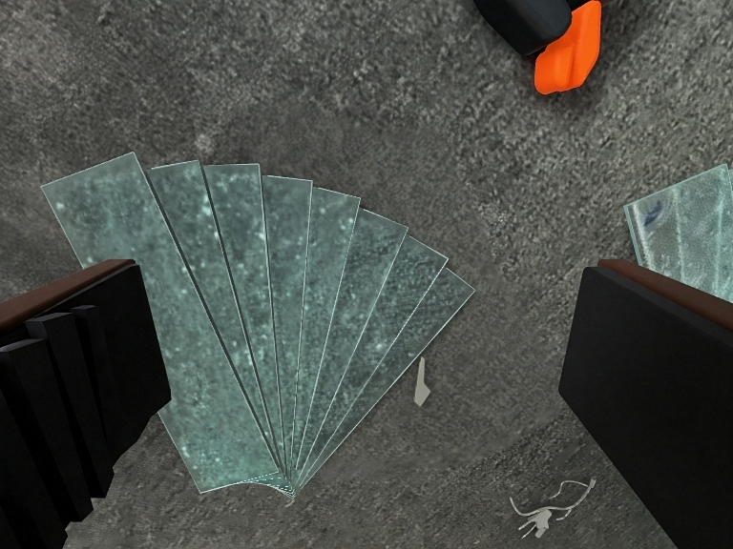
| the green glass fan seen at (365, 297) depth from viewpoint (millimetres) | 158 |
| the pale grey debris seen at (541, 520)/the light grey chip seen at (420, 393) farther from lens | pale grey debris |
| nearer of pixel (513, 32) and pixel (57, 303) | pixel (57, 303) |
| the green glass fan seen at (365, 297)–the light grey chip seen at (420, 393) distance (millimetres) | 62 |
